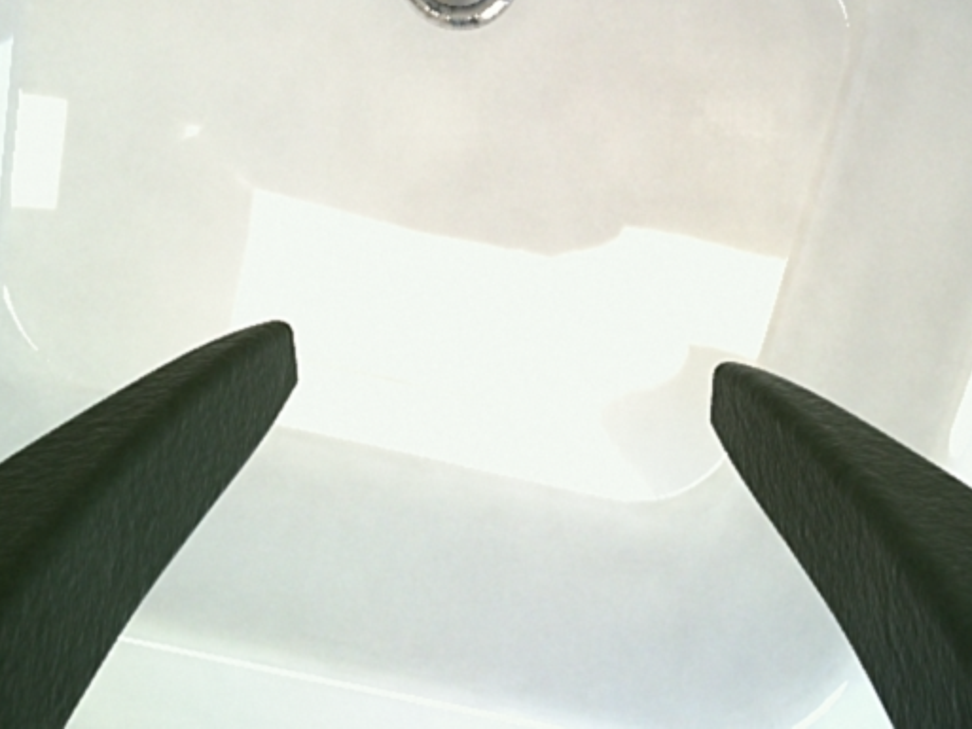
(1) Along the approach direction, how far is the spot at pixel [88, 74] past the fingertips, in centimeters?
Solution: Estimated 28.4 centimeters.
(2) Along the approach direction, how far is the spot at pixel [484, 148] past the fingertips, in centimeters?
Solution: Estimated 28.2 centimeters.
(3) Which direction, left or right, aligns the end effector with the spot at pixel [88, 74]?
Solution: From what I can see, left.
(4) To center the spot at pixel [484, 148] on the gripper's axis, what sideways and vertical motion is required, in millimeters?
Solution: The sideways and vertical offset from the gripper's axis to the spot at pixel [484, 148] is 23 millimeters left and 24 millimeters down.
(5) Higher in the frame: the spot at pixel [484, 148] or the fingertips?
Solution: In the frame, the spot at pixel [484, 148] appears higher than the fingertips.
